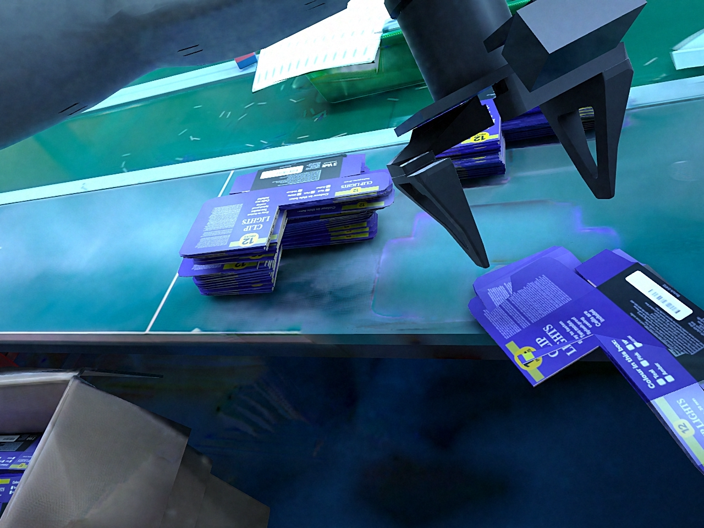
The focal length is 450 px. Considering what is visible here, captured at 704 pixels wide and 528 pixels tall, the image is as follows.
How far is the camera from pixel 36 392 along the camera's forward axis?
2.223ft

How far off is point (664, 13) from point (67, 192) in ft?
3.33

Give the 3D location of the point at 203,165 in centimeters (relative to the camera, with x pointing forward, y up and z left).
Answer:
(74.4, 16.3, 24.5)

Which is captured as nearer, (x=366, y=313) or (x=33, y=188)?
(x=366, y=313)

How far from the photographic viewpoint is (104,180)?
0.83 m

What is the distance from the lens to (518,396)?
1093 mm

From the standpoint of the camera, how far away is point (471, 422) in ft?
3.57

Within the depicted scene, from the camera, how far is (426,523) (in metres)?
0.98

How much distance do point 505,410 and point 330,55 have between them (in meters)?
0.88

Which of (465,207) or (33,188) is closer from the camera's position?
(465,207)

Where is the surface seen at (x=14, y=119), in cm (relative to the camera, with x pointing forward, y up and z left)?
(24.1, 7.7, 18.1)

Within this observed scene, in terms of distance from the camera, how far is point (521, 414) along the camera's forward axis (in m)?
1.06

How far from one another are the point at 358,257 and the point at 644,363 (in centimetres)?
28.0

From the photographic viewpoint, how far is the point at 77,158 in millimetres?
963

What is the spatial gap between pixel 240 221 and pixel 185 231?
0.21 metres

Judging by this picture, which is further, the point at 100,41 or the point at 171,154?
the point at 171,154

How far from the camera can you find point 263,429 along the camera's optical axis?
1.25 metres
